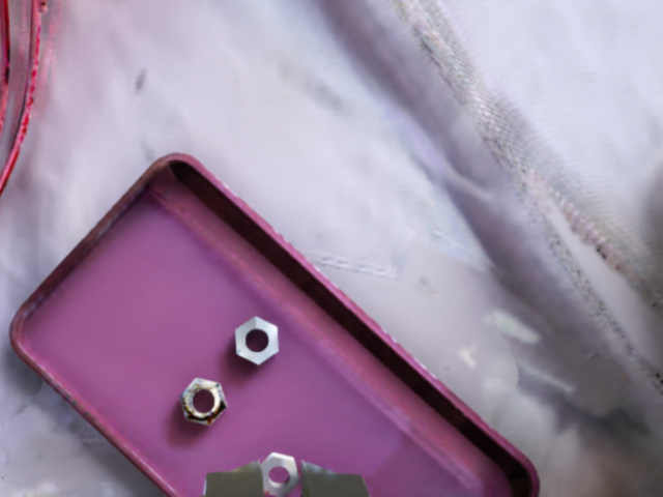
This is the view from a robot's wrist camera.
- Fingertips: closer than 0.08 m to the hex nut seen at column 261, row 325?
- yes
